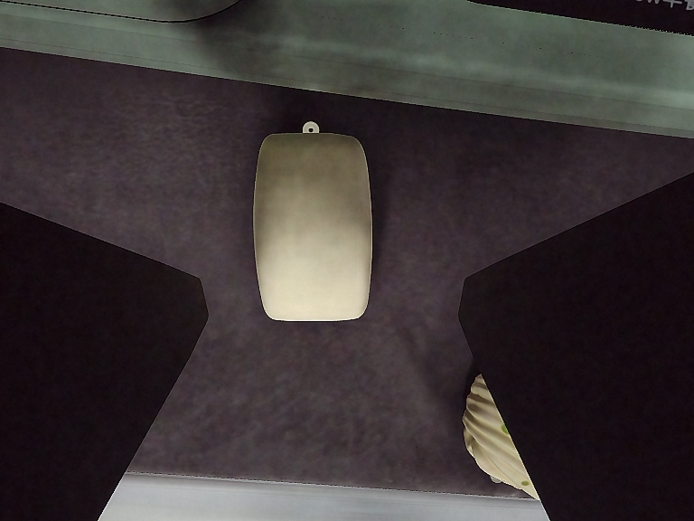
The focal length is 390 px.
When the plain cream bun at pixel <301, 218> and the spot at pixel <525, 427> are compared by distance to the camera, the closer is the spot at pixel <525, 427>.
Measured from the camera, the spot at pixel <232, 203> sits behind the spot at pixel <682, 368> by 116 mm.
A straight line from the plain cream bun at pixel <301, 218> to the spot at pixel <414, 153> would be 66 mm long.
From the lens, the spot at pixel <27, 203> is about 147 mm away.
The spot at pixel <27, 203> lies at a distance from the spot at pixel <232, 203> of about 76 mm.
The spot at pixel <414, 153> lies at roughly 152 mm from the camera.
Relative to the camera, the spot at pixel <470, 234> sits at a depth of 156 mm.
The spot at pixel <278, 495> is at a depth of 160 mm.
